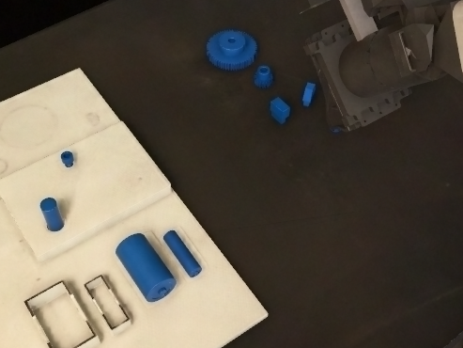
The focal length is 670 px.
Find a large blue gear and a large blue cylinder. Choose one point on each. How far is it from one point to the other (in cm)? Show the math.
Large blue gear: pixel (244, 51), depth: about 83.0 cm
Large blue cylinder: pixel (139, 256), depth: about 62.2 cm
Difference in the image plane: about 24.3 cm
Depth difference = 83.0 - 62.2 = 20.8 cm
Distance = sqrt(difference in the image plane^2 + depth difference^2) = sqrt(24.3^2 + 20.8^2) = 32.0 cm
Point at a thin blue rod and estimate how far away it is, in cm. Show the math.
Pixel: (177, 251)
Opposite edges: (167, 232), (197, 274)
Size in the image = sqrt((197 - 167)^2 + (274 - 232)^2) = 52 px
Actual size: about 5.2 cm
Depth = focal length * actual size / size in the image = 670 * 5.2 / 52 = 67.0 cm
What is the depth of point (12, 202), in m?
0.675
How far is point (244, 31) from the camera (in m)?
0.867
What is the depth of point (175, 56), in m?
0.835
